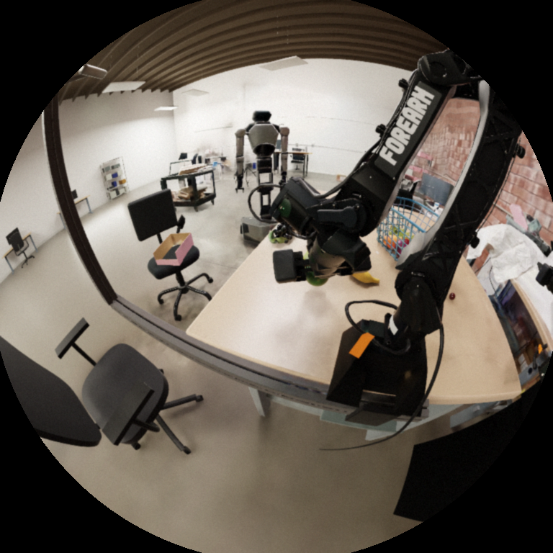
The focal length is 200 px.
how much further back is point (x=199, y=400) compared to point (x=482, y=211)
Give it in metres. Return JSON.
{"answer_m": 0.916}
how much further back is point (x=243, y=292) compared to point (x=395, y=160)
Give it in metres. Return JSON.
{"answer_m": 0.331}
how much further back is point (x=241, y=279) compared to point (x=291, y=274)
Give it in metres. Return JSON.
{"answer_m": 0.166}
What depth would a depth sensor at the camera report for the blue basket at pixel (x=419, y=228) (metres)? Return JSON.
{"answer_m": 0.397}
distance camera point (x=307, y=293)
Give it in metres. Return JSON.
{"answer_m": 0.472}
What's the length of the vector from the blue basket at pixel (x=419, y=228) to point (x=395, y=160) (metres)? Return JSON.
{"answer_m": 0.354}
